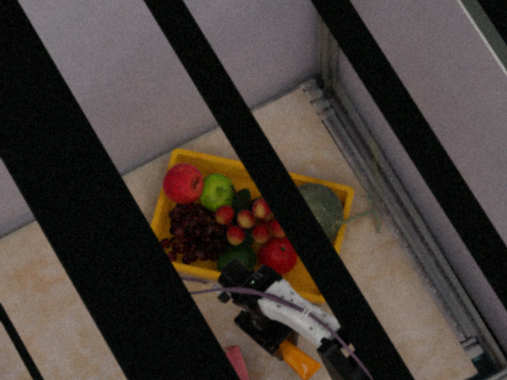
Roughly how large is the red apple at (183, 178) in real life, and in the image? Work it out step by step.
True size ≈ 8.2 cm
Edges: (183, 162), (183, 204)
Size in pixels = 204 − 162 = 42 px
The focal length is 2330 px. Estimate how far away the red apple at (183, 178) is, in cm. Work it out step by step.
Distance from the camera = focal length × true size ÷ size in pixels = 2330 × 8.2 ÷ 42 = 454.9 cm
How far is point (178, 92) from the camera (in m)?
4.539
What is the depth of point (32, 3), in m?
3.911
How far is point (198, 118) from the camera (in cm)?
470.0
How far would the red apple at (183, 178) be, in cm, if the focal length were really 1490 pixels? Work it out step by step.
Distance from the camera = focal length × true size ÷ size in pixels = 1490 × 8.2 ÷ 42 = 290.9 cm
